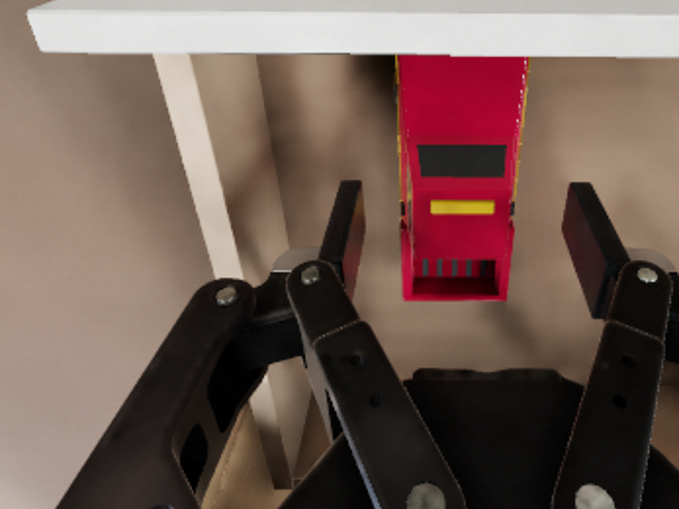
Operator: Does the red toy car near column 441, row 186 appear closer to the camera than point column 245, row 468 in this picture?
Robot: yes
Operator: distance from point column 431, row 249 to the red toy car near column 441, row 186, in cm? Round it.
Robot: 3 centimetres
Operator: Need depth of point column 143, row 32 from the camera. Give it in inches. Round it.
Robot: 4 inches
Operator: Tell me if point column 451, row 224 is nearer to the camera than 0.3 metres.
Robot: yes
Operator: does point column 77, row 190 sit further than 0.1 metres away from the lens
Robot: yes
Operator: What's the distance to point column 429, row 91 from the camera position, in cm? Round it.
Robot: 15 centimetres
